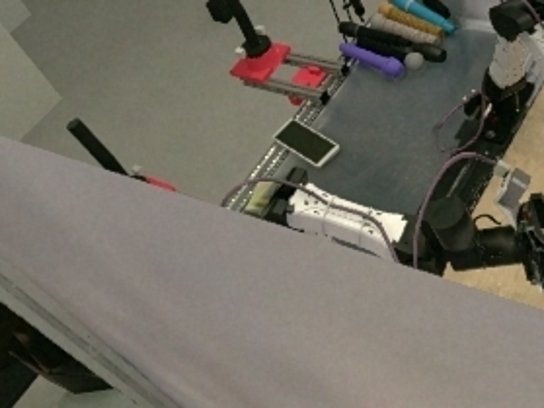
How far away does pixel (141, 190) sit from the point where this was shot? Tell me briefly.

0.47 metres, roughly.

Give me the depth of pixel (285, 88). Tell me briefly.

It's 1.89 metres away.

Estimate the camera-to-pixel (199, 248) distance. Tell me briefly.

About 0.50 metres from the camera.

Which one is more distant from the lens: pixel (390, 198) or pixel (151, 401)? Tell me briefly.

That would be pixel (390, 198).

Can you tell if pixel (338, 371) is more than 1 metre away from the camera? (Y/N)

N.

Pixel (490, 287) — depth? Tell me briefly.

1.34 metres from the camera.

